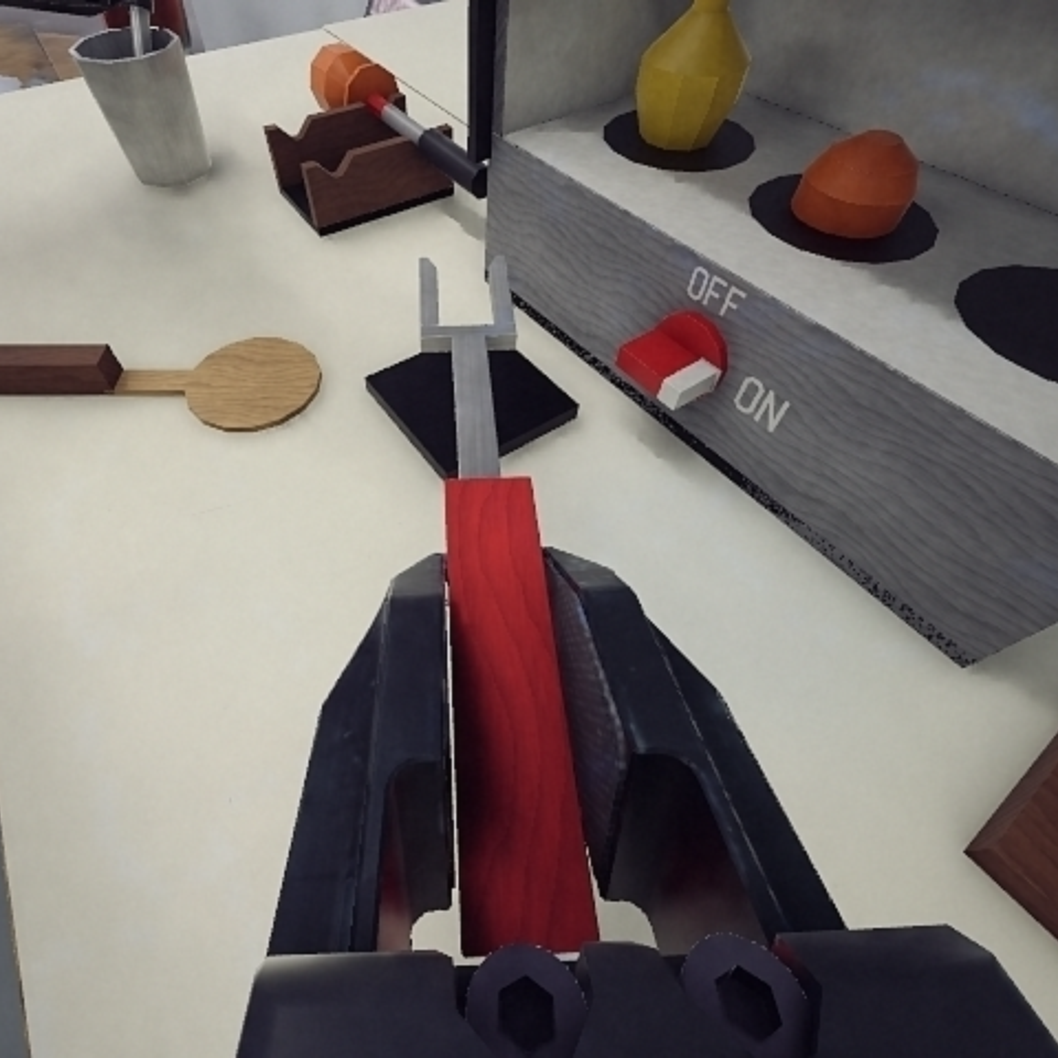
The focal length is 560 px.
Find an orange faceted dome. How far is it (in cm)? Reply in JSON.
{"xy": [827, 195], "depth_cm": 21.2}
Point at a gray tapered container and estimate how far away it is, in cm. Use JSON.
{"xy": [153, 87], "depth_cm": 36.6}
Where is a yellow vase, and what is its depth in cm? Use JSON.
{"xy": [691, 87], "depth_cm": 23.7}
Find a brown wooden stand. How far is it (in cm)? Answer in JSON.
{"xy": [1052, 836], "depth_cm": 16.3}
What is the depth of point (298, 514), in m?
0.25
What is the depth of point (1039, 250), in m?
0.21
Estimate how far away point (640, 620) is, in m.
0.07
